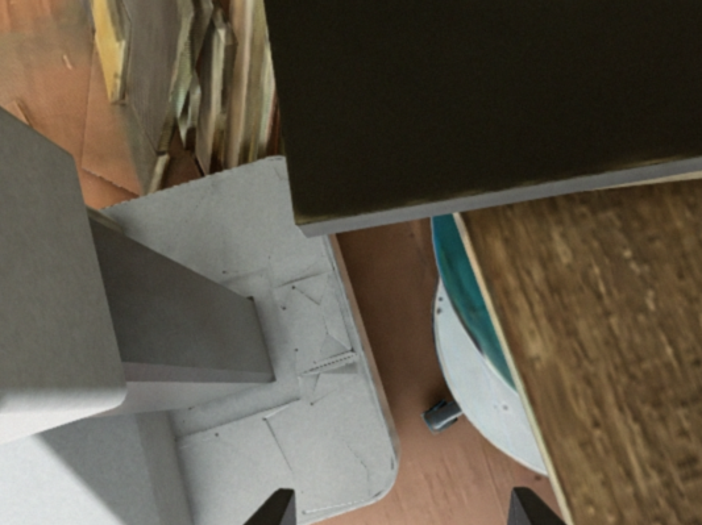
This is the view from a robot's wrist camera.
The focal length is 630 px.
(1) How much reach is still needed along the approach axis to get level with point column 28, row 266? Roughly is fine.
Solution: 19 centimeters
(2) What's the forward offset of point column 49, row 225 from the fingertips along the tool axis? Roughly is fine.
Solution: 23 centimeters
(3) How far across, left or right, is point column 49, row 225 from the jaws? Roughly is fine.
Solution: 19 centimeters left
(4) Does reaching point column 28, row 266 mean moving the hand left or right?
Solution: left
